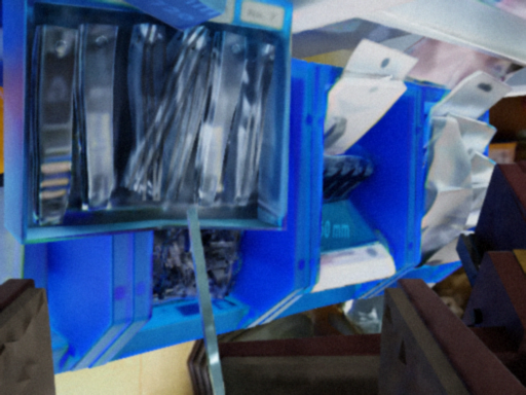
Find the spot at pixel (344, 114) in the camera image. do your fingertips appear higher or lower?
lower
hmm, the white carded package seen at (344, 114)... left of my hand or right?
right
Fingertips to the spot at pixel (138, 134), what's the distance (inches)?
about 6.5 inches
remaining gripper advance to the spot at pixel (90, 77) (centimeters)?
about 14.4 centimeters
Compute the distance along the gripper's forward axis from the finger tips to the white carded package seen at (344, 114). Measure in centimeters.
about 29.3 centimeters
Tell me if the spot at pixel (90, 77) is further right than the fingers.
no
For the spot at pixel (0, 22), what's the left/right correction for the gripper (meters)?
left: 0.097 meters
